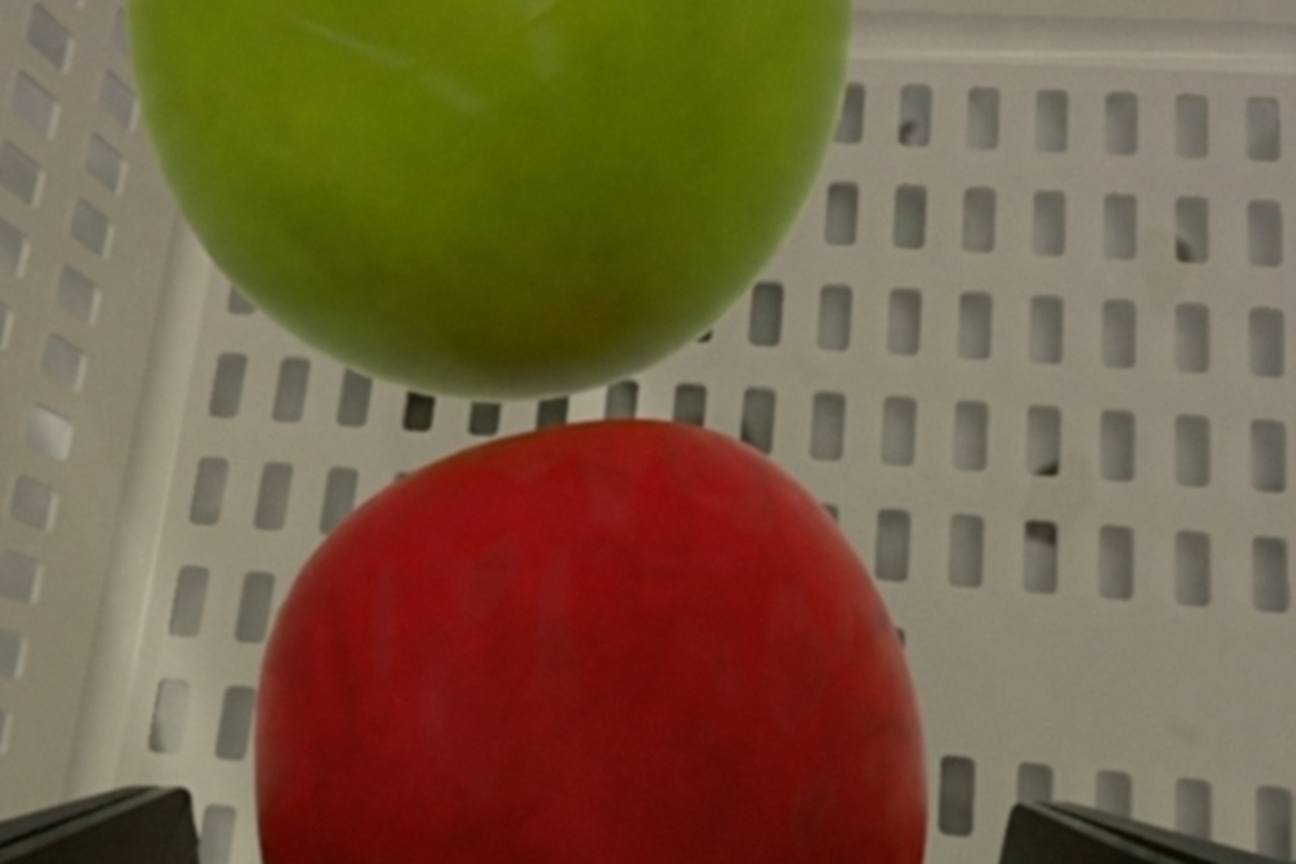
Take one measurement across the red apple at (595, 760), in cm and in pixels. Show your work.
True size: about 6.0 cm
Opposite edges: (255, 760), (926, 760)
Size in pixels = 926 - 255 = 671 px
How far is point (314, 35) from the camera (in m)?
0.117
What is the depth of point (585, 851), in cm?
10.2
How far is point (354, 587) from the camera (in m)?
0.113
